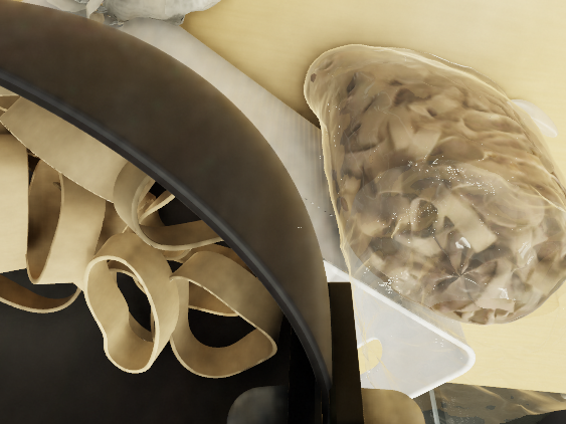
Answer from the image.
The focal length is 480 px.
Input: would the rubber band at column 146, row 259 be more than 2.1 in across
Answer yes or no.
Output: no
Input: Could you tell me how long the rubber band at column 146, row 259 is in the real world?
Output: 1.7 in
Input: Camera distance of the rubber band at column 146, row 259?
Output: 5.6 in
